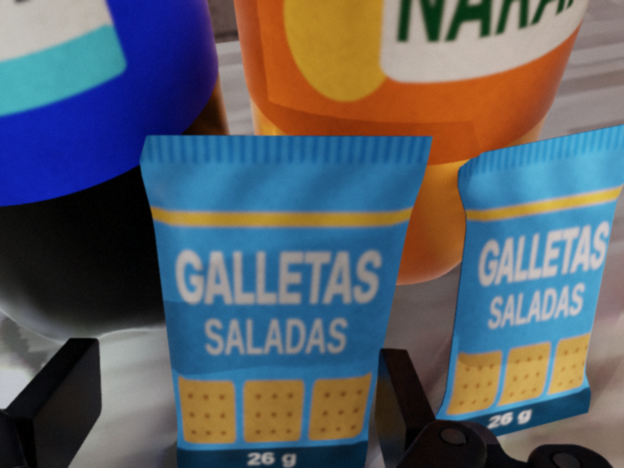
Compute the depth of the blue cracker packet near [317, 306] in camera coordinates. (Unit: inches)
The z-distance from the camera to the blue cracker packet near [317, 306] is 6.2 inches.
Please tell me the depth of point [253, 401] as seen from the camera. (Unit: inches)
The estimated depth of point [253, 401] from the camera is 6.7 inches.
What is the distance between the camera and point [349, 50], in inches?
The range from the camera to point [349, 50] is 5.5 inches.
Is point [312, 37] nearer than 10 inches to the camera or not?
Yes
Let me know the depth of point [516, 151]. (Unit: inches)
Point [516, 151] appears at a camera distance of 6.4 inches.
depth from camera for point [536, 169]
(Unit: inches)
Seen from the camera, point [536, 169] lies at a depth of 6.4 inches.
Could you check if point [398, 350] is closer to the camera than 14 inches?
Yes
